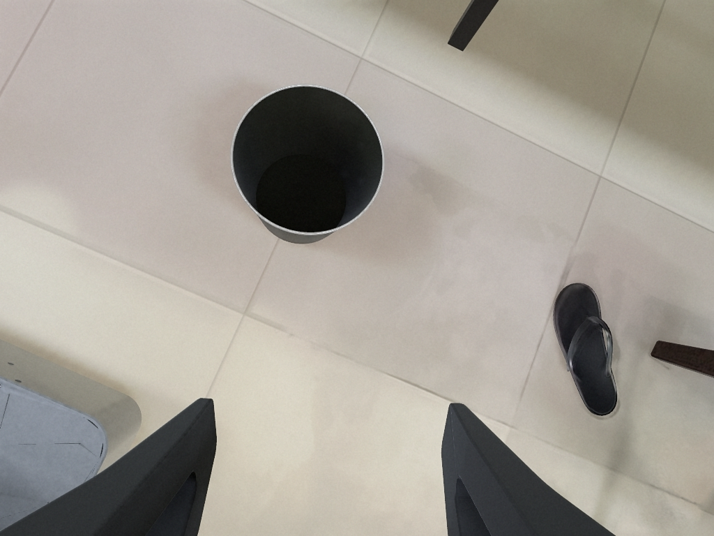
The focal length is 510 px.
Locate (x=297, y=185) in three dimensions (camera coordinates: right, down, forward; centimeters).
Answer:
(-12.5, -17.2, 106.9)

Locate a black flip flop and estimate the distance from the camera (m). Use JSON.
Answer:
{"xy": [587, 326], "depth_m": 1.128}

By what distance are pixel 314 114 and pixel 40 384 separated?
618mm

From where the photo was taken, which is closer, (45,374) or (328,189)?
(45,374)

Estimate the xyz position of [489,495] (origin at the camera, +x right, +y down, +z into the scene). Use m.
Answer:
(0.020, 0.035, 0.078)

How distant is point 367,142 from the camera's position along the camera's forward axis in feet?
2.838

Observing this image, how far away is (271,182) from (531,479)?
102.8cm

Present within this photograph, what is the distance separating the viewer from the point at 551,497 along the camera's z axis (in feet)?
0.232

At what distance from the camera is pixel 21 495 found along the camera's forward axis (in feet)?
2.387

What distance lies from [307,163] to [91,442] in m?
0.643

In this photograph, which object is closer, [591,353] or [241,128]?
[241,128]

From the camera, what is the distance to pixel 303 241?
0.972 m

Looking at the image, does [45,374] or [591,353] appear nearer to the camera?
[45,374]

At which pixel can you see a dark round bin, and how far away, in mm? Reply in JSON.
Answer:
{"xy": [305, 185], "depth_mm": 1072}

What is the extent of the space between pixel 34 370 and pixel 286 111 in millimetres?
596

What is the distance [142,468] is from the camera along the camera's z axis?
0.077 metres

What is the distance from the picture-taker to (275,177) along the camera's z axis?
1064 mm

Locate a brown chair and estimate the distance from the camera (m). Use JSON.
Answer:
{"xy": [689, 358], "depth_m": 1.059}

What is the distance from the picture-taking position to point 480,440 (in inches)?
3.46

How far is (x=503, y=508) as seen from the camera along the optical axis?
72 mm
